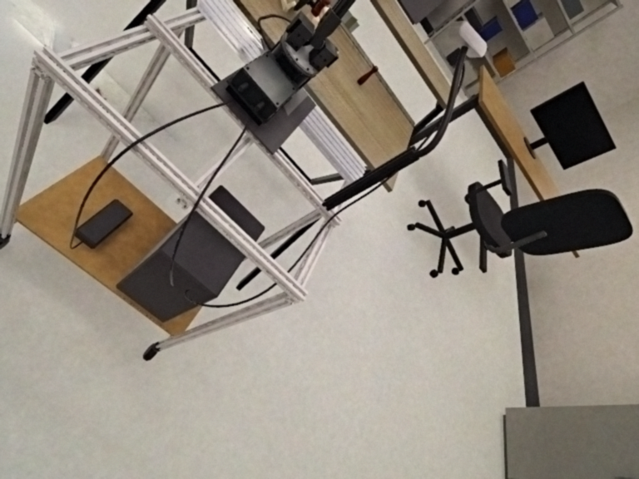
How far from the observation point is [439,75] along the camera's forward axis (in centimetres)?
120.7

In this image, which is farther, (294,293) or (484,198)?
(484,198)

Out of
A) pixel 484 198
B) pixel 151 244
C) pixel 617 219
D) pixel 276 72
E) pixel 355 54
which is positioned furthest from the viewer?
pixel 484 198

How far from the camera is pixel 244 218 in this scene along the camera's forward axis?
885mm

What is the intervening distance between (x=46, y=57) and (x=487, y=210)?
238.4 centimetres

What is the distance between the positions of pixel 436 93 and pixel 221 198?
0.768 m

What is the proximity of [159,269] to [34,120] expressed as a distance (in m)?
0.348

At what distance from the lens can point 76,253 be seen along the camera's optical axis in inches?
34.18

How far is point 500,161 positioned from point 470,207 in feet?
1.062

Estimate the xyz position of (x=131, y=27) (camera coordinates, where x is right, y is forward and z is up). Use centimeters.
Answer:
(-55.9, 103.1, 63.0)

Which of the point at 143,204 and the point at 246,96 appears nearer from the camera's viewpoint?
the point at 246,96

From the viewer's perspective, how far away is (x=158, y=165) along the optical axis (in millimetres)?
495

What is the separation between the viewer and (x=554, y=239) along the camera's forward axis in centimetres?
204.5

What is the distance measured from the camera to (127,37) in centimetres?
56.4

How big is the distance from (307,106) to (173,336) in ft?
2.291

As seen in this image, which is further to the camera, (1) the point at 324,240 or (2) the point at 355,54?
(2) the point at 355,54

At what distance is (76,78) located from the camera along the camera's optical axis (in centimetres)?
45.6

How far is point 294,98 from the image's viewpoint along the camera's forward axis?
0.776 meters

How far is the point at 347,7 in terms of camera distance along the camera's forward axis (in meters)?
0.624

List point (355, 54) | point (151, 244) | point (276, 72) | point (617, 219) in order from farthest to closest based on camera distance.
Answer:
point (617, 219)
point (355, 54)
point (151, 244)
point (276, 72)

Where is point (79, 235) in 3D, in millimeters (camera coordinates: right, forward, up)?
(-596, 864, 9)

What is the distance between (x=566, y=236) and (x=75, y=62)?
233.3 centimetres

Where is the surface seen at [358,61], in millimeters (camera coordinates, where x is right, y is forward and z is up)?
(122, 1100, 562)
